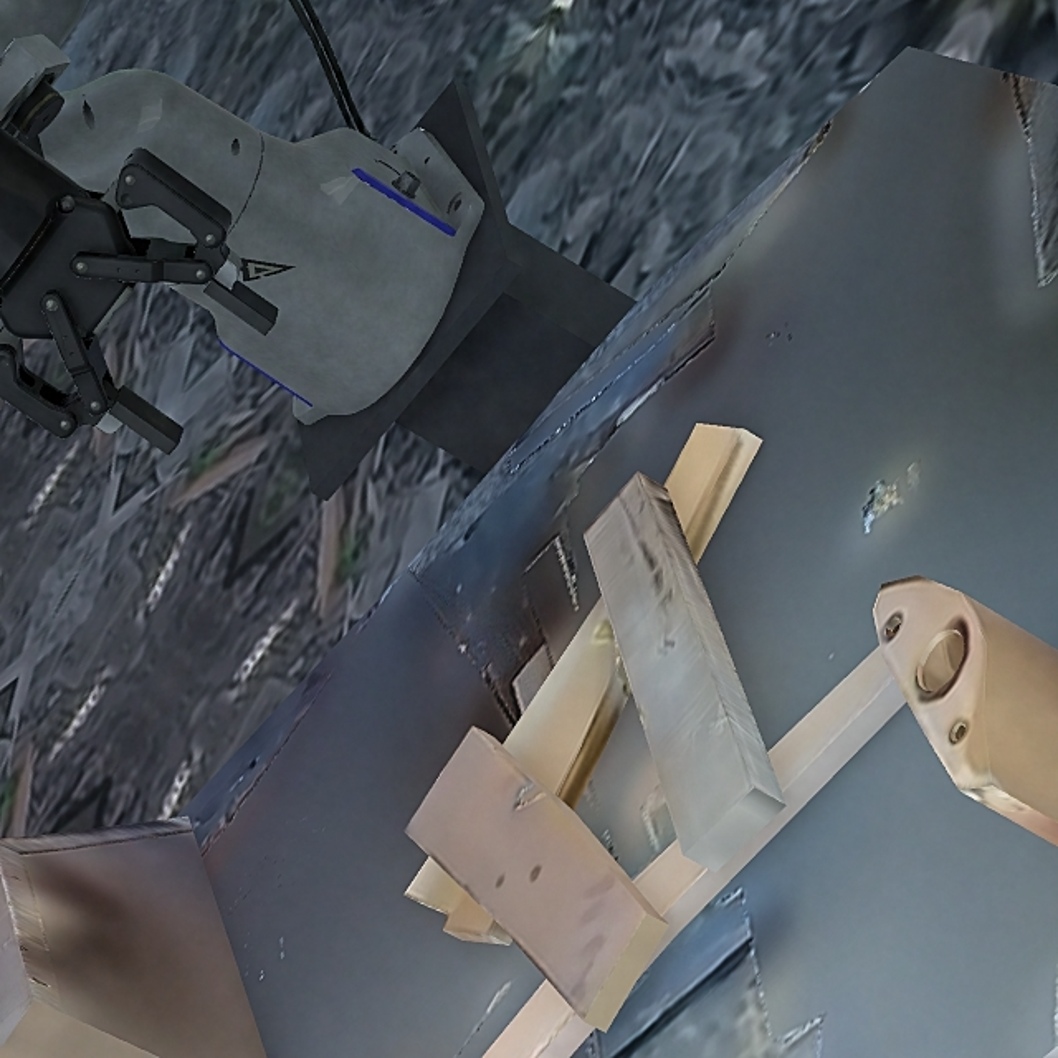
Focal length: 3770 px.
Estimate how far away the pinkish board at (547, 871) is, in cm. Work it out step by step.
Actual size ~ 6.7 cm
Endpoints: (495, 920), (590, 831)
Size in pixels = sqrt((590 - 495)**2 + (920 - 831)**2) = 130 px
Distance = focal length * actual size / size in pixels = 3770 * 6.7 / 130 = 194.3 cm
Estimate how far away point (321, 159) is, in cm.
231.0
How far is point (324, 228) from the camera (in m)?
2.274
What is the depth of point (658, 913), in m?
1.779
